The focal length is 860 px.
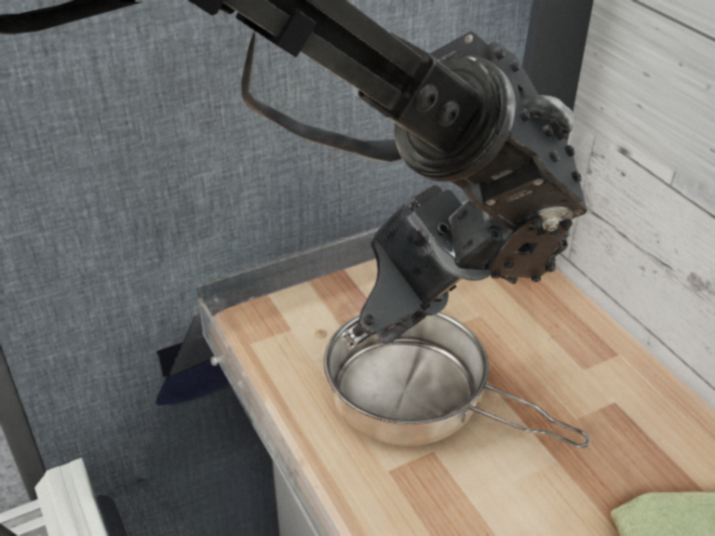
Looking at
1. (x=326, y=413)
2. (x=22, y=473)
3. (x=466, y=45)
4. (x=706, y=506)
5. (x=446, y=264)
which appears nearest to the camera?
(x=466, y=45)

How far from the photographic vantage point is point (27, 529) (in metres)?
0.485

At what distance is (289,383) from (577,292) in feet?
0.705

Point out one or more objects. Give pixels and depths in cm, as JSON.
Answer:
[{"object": "silver metal pan", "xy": [419, 396], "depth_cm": 52.5}]

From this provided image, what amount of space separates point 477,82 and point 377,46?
0.189ft

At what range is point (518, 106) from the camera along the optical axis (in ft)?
1.104

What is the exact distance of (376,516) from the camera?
1.513 feet

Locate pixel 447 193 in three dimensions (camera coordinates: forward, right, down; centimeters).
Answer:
(43.5, 4.5, -3.8)

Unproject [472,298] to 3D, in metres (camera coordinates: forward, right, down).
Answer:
(0.598, 0.080, 0.021)

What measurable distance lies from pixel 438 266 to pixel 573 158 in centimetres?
8.7

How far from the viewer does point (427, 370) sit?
1.778 feet

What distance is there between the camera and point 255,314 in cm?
58.5

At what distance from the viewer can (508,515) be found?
46.2cm

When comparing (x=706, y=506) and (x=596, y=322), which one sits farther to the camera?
(x=596, y=322)

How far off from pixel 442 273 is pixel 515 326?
0.165 metres

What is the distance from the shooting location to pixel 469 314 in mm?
586

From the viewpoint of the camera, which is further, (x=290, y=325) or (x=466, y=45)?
(x=290, y=325)

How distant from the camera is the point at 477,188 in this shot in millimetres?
358
